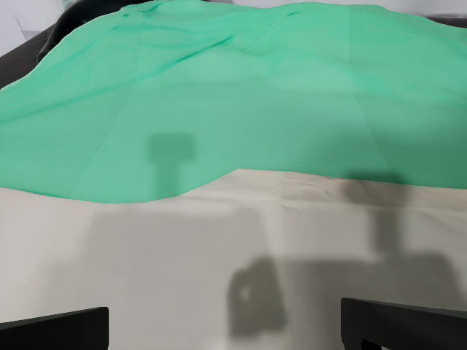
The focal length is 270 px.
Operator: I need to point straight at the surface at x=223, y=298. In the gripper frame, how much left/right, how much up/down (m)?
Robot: 0.004 meters left and 0.033 meters down
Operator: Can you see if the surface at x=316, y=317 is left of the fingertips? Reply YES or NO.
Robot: NO
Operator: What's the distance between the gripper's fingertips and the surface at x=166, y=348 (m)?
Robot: About 0.094 meters
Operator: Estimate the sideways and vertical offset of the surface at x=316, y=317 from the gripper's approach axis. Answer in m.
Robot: 0.056 meters right and 0.041 meters down
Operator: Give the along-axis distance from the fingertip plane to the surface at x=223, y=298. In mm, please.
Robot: About 87 millimeters
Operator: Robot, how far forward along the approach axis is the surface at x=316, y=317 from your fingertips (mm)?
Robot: About 79 millimeters
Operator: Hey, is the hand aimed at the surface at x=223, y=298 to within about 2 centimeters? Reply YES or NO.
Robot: NO
